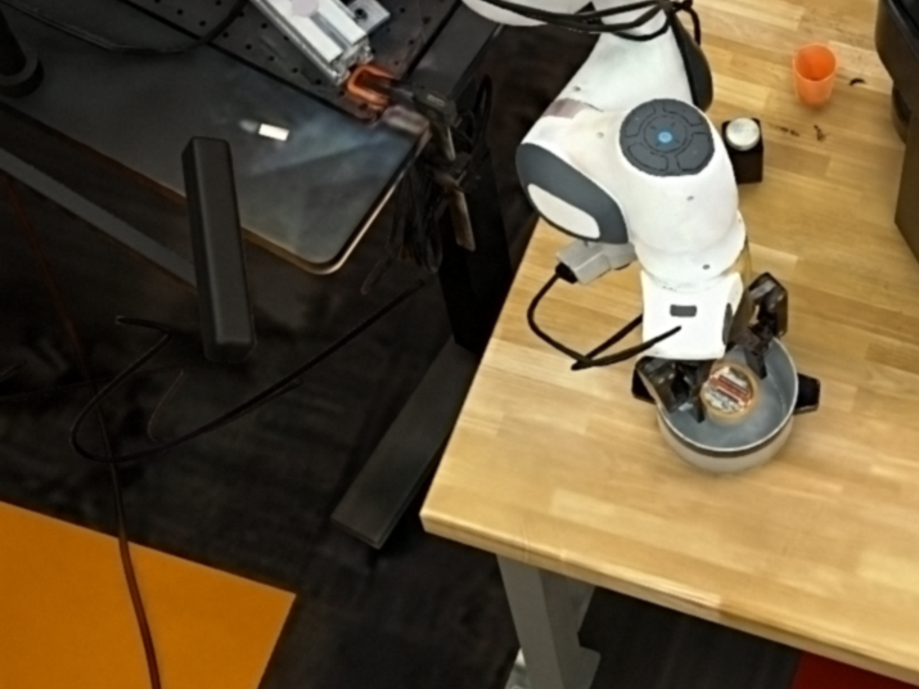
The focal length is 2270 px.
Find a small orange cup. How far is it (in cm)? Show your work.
Location: (818, 67)
Edges: (815, 43), (815, 106)
Span in the image = 106 − 43 = 63 px
Physical span ≈ 5.9 cm
Distance from the camera = focal length × physical span / span in the image = 2270 × 5.9 / 63 = 212.6 cm
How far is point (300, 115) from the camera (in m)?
2.057
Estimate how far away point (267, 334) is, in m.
2.870
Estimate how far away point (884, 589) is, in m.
1.946
